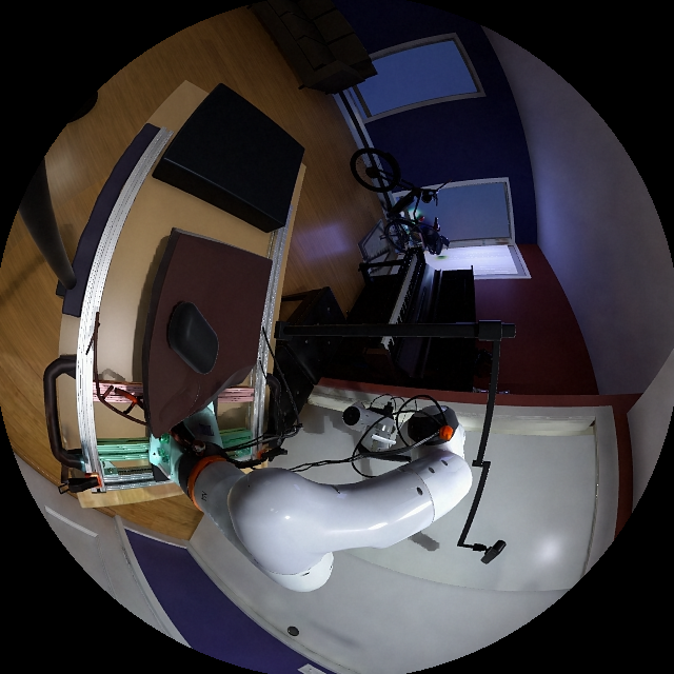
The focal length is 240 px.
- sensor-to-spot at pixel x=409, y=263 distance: 201.9 cm
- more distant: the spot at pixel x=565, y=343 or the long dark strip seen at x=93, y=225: The spot at pixel x=565, y=343
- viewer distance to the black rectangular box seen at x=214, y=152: 39.2 cm
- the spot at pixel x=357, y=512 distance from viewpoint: 22.6 cm
